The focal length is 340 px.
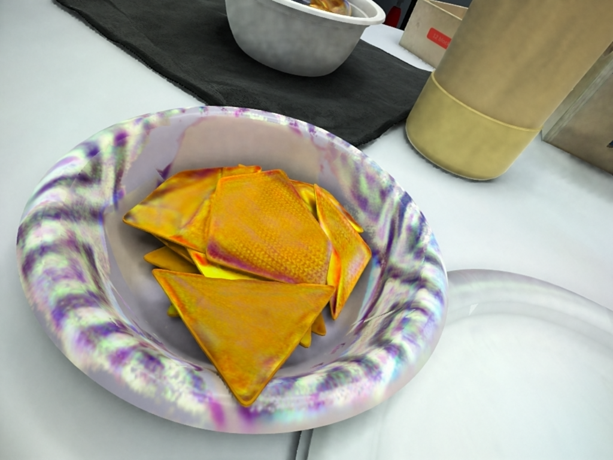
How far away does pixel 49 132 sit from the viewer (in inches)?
7.08

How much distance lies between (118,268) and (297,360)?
75 mm

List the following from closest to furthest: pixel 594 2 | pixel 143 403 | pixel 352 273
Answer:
pixel 143 403
pixel 352 273
pixel 594 2

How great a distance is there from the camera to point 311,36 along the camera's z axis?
0.879ft

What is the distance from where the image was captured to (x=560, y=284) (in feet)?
0.699

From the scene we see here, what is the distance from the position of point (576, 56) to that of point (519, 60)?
3.2 cm

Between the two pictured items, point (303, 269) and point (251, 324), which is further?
point (303, 269)

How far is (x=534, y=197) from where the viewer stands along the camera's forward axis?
11.25 inches

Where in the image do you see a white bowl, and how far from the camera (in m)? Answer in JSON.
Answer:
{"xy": [328, 45], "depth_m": 0.279}

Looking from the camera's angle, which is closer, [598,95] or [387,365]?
[387,365]

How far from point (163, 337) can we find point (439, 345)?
11.4 cm

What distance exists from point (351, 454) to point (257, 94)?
0.760ft

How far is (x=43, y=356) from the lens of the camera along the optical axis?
110 mm

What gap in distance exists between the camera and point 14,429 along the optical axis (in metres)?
0.096

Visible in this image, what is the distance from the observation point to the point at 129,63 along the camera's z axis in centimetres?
25.1

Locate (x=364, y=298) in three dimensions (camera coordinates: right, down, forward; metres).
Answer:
(0.026, 0.030, 0.151)

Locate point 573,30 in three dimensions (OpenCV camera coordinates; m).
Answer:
(0.153, -0.114, 0.196)

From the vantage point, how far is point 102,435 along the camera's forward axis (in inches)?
3.95

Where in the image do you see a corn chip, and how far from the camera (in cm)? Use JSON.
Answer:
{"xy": [248, 323], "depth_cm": 10.3}
